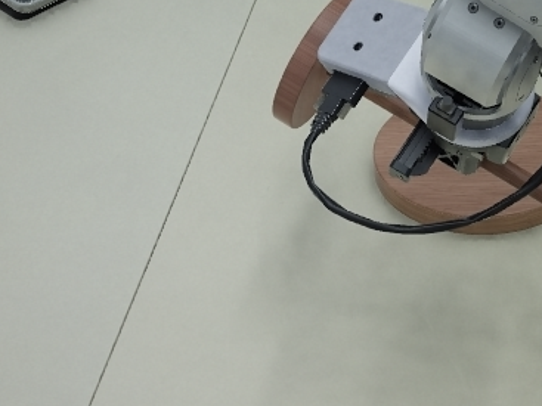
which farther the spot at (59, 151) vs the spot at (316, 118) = the spot at (59, 151)
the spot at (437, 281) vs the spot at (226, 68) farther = the spot at (226, 68)
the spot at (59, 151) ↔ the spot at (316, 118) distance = 332 mm
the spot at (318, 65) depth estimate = 1010 mm
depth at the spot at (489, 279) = 1092 mm
